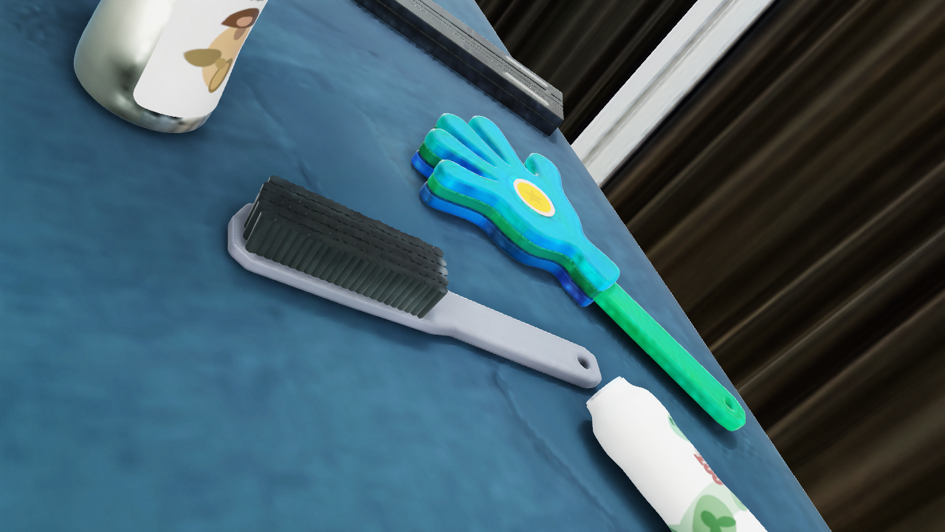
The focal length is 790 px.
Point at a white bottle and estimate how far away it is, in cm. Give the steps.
Pixel: (652, 433)
Opposite edges: (642, 494), (696, 450)
Size in the image = √((696 - 642)² + (494 - 450)²) = 70 px
True size ≈ 3.3 cm
Depth = focal length × true size / size in the image = 790 × 3.3 / 70 = 37.2 cm
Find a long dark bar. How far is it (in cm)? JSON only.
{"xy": [531, 105], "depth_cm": 64.0}
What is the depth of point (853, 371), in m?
0.780
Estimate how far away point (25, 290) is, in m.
0.258
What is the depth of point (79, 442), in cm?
23.4
